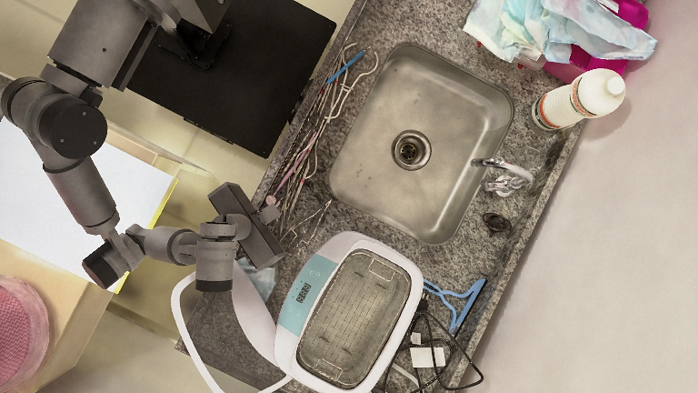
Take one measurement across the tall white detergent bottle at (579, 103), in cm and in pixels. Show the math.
True span ~ 6.9 cm
Endpoints: (570, 84), (587, 118)
Span in pixels = sqrt((587 - 570)**2 + (118 - 84)**2) = 38 px
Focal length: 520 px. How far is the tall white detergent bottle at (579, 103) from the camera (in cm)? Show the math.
Depth = focal length * true span / span in pixels = 520 * 6.9 / 38 = 94.4 cm
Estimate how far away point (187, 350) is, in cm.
106.5
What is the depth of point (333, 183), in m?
1.224
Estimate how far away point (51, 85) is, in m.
0.670
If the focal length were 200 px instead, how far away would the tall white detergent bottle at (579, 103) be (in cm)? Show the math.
Depth = focal length * true span / span in pixels = 200 * 6.9 / 38 = 36.3 cm
